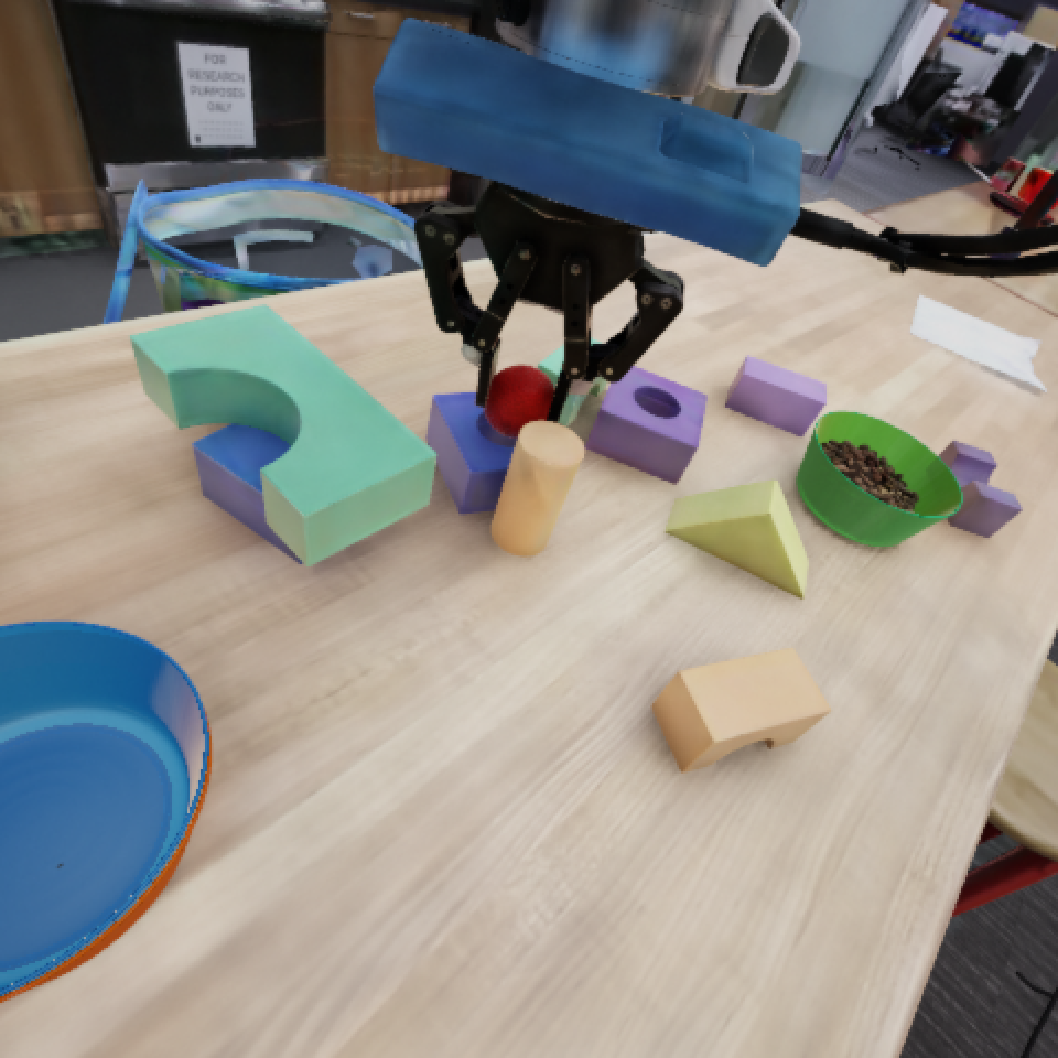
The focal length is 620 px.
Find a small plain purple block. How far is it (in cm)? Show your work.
Position in the image: (770, 386)
Edges: (734, 379), (819, 412)
Apparent size = sqrt((819 - 734)**2 + (412 - 379)**2) = 91 px
Physical size ~ 7.9 cm
Depth = focal length * physical size / apparent size = 620 * 7.9 / 91 = 53.8 cm
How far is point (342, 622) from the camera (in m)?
0.321
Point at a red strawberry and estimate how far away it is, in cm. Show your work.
Position in the image: (525, 400)
Edges: (508, 436), (529, 366)
Apparent size = sqrt((529 - 508)**2 + (436 - 366)**2) = 73 px
Physical size ~ 4.3 cm
Depth = focal length * physical size / apparent size = 620 * 4.3 / 73 = 36.5 cm
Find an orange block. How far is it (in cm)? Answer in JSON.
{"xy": [721, 724], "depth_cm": 29.2}
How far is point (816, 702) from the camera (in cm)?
31.5
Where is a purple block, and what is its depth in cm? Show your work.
Position in the image: (631, 417)
Edges: (602, 404), (698, 442)
Apparent size = sqrt((698 - 602)**2 + (442 - 404)**2) = 103 px
Physical size ~ 7.4 cm
Depth = focal length * physical size / apparent size = 620 * 7.4 / 103 = 44.5 cm
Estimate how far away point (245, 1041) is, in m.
0.208
